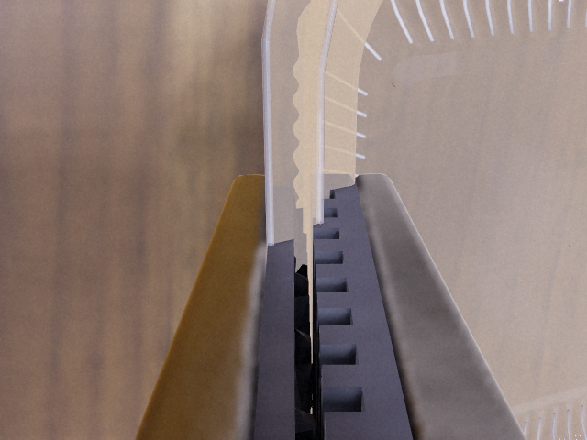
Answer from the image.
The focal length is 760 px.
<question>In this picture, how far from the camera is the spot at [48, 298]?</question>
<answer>roughly 4.6 in</answer>
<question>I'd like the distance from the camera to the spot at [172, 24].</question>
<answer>roughly 4.2 in</answer>
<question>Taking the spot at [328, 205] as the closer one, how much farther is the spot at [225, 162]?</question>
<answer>roughly 2.3 in</answer>
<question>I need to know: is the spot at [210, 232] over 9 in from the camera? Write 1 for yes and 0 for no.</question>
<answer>0</answer>
